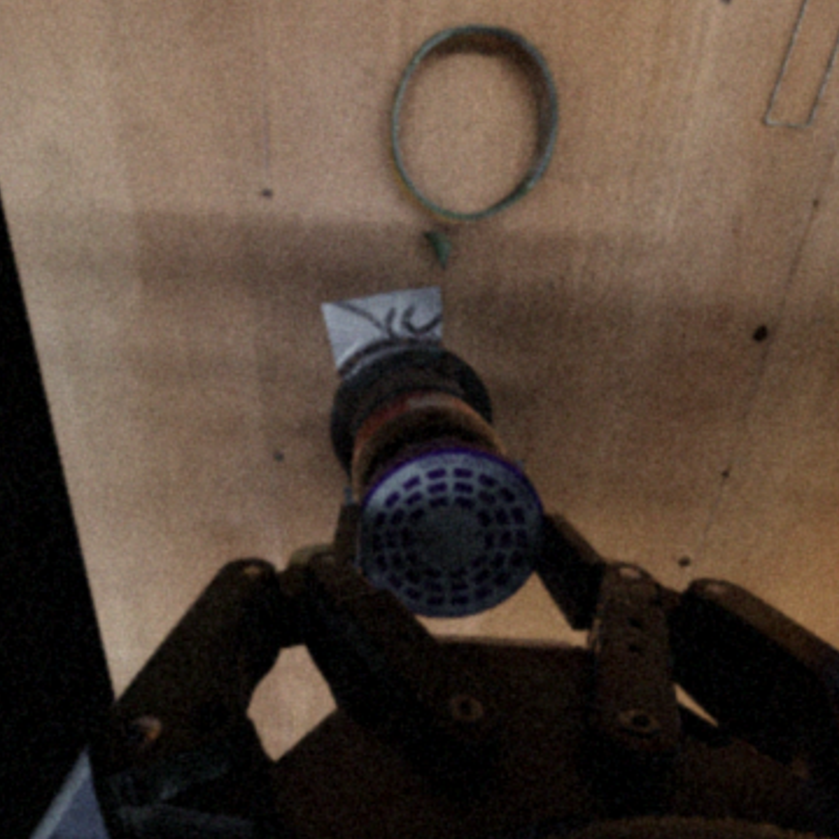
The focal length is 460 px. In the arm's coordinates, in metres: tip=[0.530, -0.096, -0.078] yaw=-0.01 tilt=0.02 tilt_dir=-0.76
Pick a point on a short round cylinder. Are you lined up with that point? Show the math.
Short round cylinder: at (516, 45)
Spot straight below the gripper: (437, 510)
Gap right in the image ≈ 0.036 m
Gap up in the image ≈ 0.190 m
Image right, in the arm's axes = (cos(yaw), sin(yaw)) = (cos(-0.01), sin(-0.01)) = (1.000, -0.010)
Image up, in the arm's axes = (-sin(yaw), cos(yaw)) = (0.010, 1.000)
Move = gap right × image right + gap up × image up = 0.036 × (1.000, -0.010) + 0.190 × (0.010, 1.000) = (0.038, 0.190) m
Target = tip + move = (0.530, -0.096) + (0.038, 0.190) = (0.568, 0.094) m
Distance to move = √(0.038² + 0.190²) = 0.194 m
Lined up (within 0.02 m)? 0.194 ≥ 0.02, so no
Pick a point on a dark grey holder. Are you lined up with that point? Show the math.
Dark grey holder: at (367, 360)
Spot straight below the gripper: (437, 510)
Gap right in the image ≈ -0.028 m
Gap up in the image ≈ 0.044 m
Image right, in the arm's axes = (cos(yaw), sin(yaw)) = (cos(-0.01), sin(-0.01)) = (1.000, -0.010)
Image up, in the arm's axes = (-sin(yaw), cos(yaw)) = (0.010, 1.000)
Move = gap right × image right + gap up × image up = -0.028 × (1.000, -0.010) + 0.044 × (0.010, 1.000) = (-0.028, 0.044) m
Target = tip + move = (0.530, -0.096) + (-0.028, 0.044) = (0.502, -0.052) m
Distance to move = √((-0.028)² + 0.044²) = 0.052 m
Lined up (within 0.02 m)? 0.052 ≥ 0.02, so no
